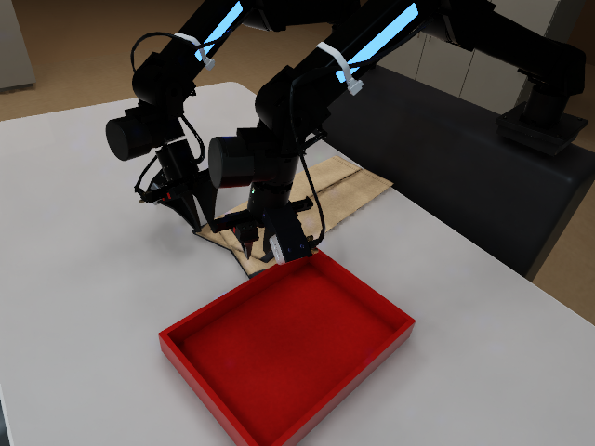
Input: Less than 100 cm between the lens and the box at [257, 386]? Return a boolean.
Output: True
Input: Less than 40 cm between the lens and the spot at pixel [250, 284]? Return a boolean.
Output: False
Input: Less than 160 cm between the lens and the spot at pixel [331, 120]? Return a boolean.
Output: True
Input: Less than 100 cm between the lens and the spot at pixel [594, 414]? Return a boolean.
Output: True
